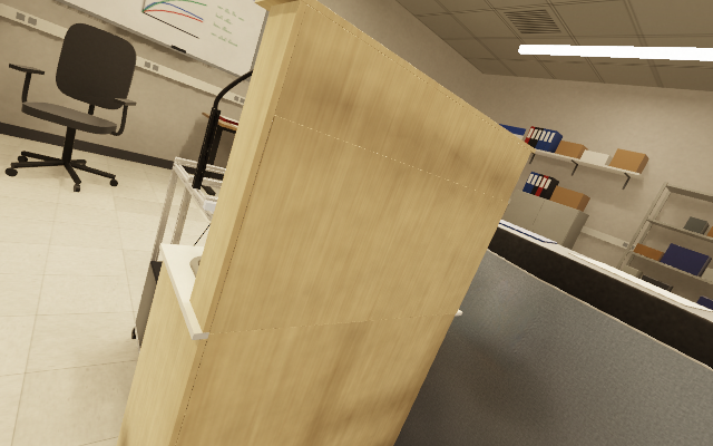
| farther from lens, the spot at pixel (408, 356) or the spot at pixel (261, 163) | the spot at pixel (408, 356) |
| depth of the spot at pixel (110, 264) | 172.1 cm |
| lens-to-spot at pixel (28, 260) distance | 153.0 cm |
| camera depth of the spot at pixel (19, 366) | 104.9 cm |
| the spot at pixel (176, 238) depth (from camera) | 104.9 cm |
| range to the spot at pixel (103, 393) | 106.4 cm |
